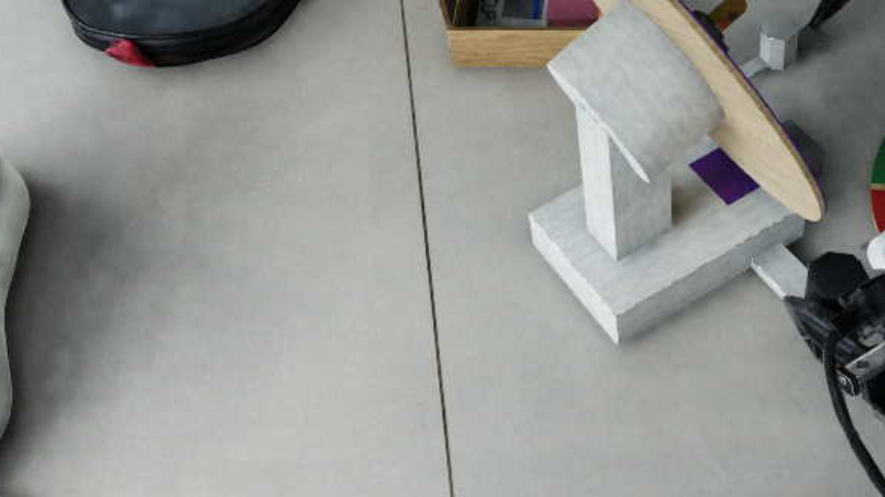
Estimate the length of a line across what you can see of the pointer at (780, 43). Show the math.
Real span ~ 3.3 cm
Edges: (766, 19), (792, 65)
Span in pixels = sqrt((792 - 766)**2 + (65 - 19)**2) = 53 px
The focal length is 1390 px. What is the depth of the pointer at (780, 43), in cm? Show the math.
Distance from the camera = focal length * real span / span in pixels = 1390 * 3.3 / 53 = 86.5 cm
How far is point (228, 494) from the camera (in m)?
0.714
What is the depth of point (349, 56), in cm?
90.5
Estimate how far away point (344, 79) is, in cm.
89.2
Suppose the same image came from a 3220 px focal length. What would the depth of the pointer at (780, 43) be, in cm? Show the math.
Distance from the camera = focal length * real span / span in pixels = 3220 * 3.3 / 53 = 200.5 cm
